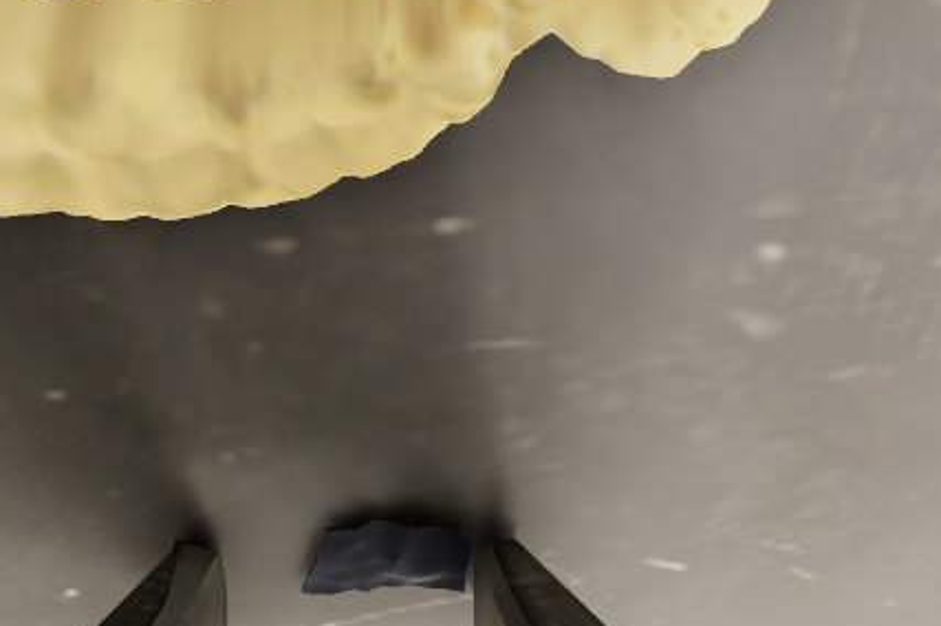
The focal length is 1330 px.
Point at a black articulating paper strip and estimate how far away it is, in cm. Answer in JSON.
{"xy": [371, 560], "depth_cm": 14.5}
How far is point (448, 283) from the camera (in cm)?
11.4
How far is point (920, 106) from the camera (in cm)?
9.8
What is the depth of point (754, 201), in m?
0.106
